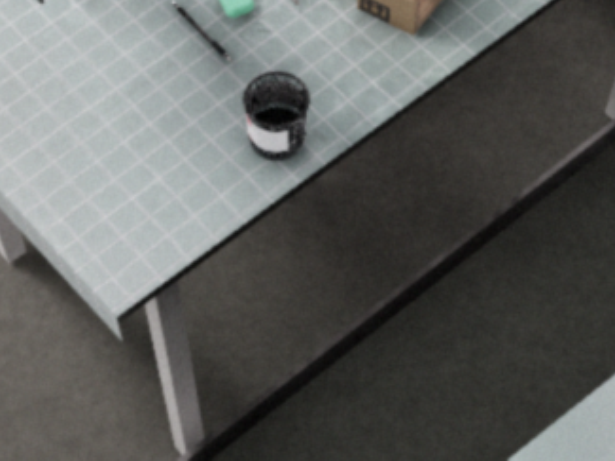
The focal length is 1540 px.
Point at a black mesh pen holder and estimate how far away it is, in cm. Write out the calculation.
Position in the image: (275, 135)
Opposite edges: (276, 71), (276, 160)
Span in the image = 160 - 71 = 89 px
True span ~ 12.2 cm
Distance = focal length * true span / span in the image = 1540 * 12.2 / 89 = 211.1 cm
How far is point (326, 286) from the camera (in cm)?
284.0
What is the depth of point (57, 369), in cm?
276.8
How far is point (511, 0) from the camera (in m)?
2.25
